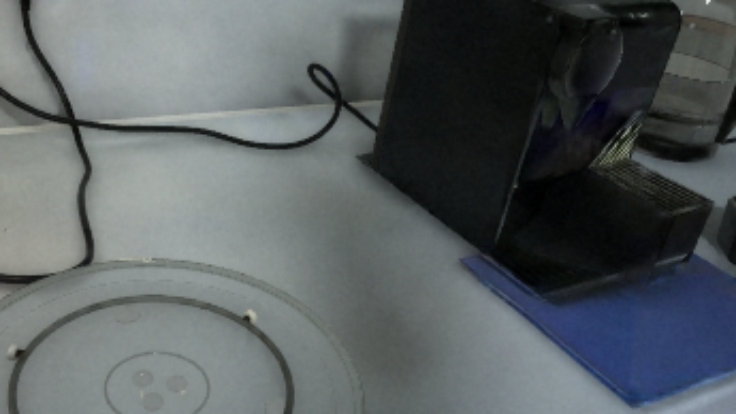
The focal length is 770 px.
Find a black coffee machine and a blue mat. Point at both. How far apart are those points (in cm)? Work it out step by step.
Black coffee machine: at (517, 45), depth: about 66.1 cm
Blue mat: at (700, 316), depth: about 66.1 cm
Offset across the image: about 28.2 cm
Depth offset = 66.1 - 66.1 = 0.0 cm
Total distance = sqrt(offset across the image^2 + depth offset^2) = sqrt(28.2^2 + 0.0^2) = 28.2 cm
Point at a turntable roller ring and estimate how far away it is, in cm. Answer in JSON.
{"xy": [248, 325], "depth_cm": 54.8}
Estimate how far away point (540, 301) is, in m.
0.65
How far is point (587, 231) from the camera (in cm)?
73.5
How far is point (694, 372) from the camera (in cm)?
58.7
